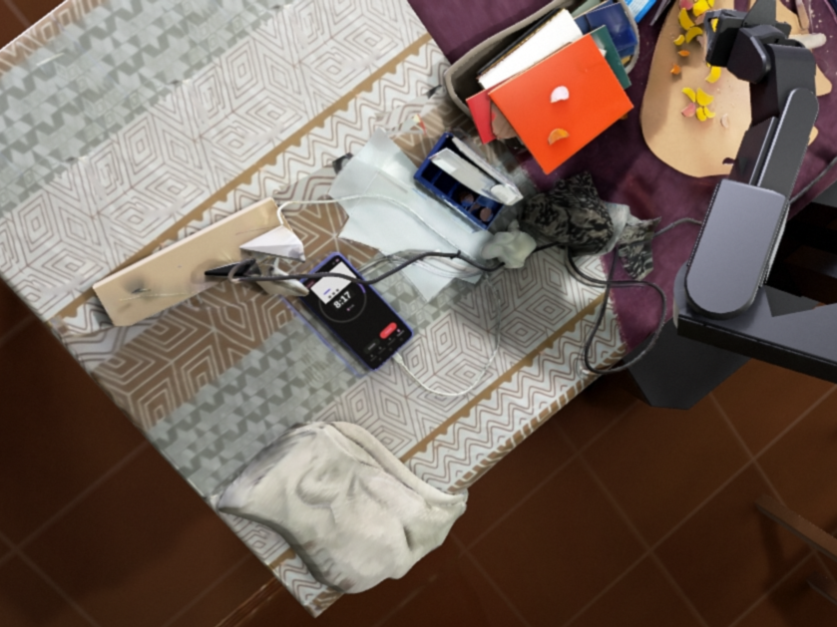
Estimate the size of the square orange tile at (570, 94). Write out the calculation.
Real span ≈ 15.4 cm
Edges: (517, 134), (609, 67)
Span in the image = √((609 − 517)² + (134 − 67)²) = 114 px
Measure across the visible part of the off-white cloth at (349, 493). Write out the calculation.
Real span ≈ 19.5 cm
Edges: (303, 561), (383, 445)
Span in the image = √((383 − 303)² + (561 − 445)²) = 141 px
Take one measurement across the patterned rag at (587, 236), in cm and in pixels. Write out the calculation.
Real span ≈ 9.1 cm
Edges: (575, 257), (610, 202)
Span in the image = √((610 − 575)² + (257 − 202)²) = 65 px
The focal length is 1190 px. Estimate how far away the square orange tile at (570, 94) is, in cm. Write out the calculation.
Depth = focal length × real span ÷ span in the image = 1190 × 15.4 ÷ 114 = 160.8 cm
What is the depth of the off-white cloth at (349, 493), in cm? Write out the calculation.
Depth = focal length × real span ÷ span in the image = 1190 × 19.5 ÷ 141 = 164.6 cm
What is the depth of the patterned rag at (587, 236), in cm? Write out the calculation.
Depth = focal length × real span ÷ span in the image = 1190 × 9.1 ÷ 65 = 166.6 cm
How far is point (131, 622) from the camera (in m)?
2.390
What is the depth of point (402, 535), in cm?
167.2
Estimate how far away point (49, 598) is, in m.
2.322
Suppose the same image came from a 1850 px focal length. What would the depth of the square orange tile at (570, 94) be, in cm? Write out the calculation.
Depth = focal length × real span ÷ span in the image = 1850 × 15.4 ÷ 114 = 249.9 cm
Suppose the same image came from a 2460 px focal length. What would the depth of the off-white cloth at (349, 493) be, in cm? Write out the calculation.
Depth = focal length × real span ÷ span in the image = 2460 × 19.5 ÷ 141 = 340.2 cm
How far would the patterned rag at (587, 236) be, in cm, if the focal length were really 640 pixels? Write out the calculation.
Depth = focal length × real span ÷ span in the image = 640 × 9.1 ÷ 65 = 89.6 cm
